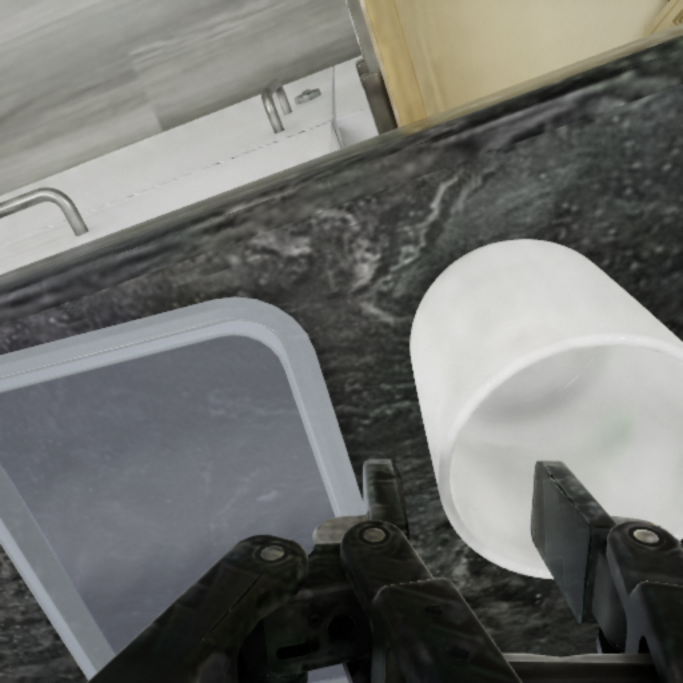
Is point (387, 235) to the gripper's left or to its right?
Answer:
Left
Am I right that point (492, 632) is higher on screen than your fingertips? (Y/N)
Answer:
N
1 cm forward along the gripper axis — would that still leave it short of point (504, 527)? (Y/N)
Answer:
Y
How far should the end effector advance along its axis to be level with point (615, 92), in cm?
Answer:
7.2 cm
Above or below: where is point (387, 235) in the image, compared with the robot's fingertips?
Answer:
Above
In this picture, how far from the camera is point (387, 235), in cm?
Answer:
23.6 cm
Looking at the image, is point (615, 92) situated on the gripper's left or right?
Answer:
Right
